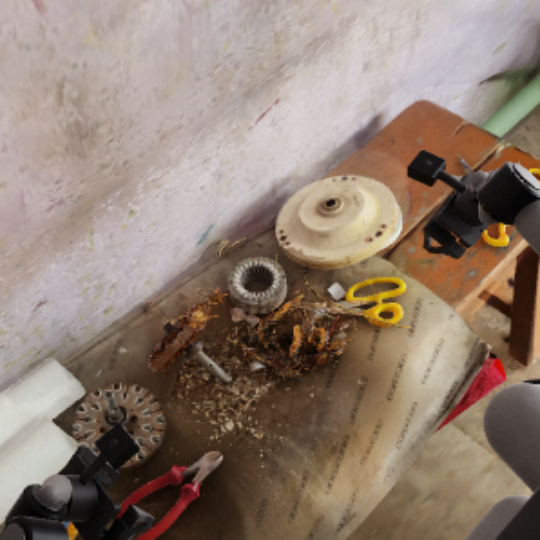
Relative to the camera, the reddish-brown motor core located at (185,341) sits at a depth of 4.7ft.
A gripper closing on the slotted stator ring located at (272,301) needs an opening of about 0.3ft.
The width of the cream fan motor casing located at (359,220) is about 0.7ft.
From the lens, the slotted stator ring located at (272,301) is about 5.0ft away.
